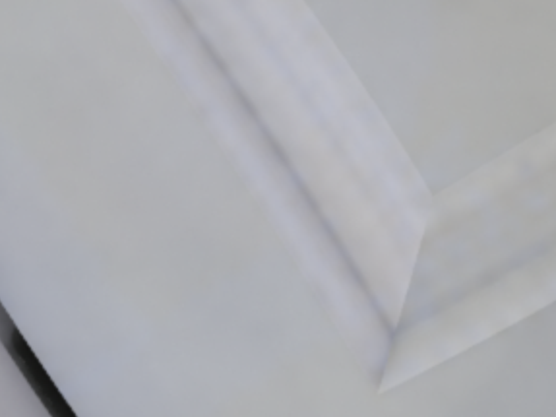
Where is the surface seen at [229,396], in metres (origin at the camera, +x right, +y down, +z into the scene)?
(-0.019, 0.077, 0.253)

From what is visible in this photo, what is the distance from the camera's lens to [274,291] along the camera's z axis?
24.1cm

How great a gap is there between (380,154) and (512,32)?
0.065m

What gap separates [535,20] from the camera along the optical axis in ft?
0.678

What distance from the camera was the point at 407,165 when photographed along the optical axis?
22.5 centimetres

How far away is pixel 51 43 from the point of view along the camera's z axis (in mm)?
246

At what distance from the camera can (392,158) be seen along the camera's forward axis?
22.5cm

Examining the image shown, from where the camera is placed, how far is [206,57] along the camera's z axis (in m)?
0.242

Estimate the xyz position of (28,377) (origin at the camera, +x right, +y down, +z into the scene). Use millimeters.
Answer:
(-120, 80, 284)

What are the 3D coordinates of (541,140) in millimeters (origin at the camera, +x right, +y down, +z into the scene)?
(93, -26, 212)

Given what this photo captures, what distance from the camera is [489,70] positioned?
0.700ft

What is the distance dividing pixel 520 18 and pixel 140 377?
20.7cm

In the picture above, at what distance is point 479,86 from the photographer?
21.5 centimetres

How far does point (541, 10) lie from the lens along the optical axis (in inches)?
8.10
